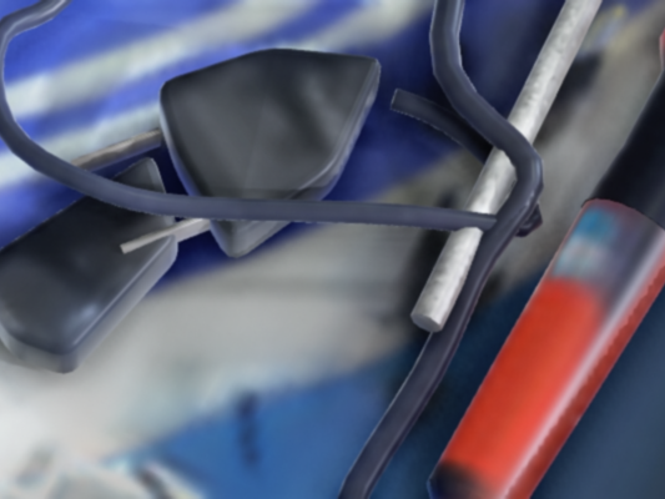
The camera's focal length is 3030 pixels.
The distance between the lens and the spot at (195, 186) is 56.8 cm.
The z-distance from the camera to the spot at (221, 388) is 56.4 cm.
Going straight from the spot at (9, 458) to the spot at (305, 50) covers 9.6 cm.
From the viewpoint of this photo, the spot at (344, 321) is 57.1 cm away.
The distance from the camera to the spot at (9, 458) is 55.6 cm.
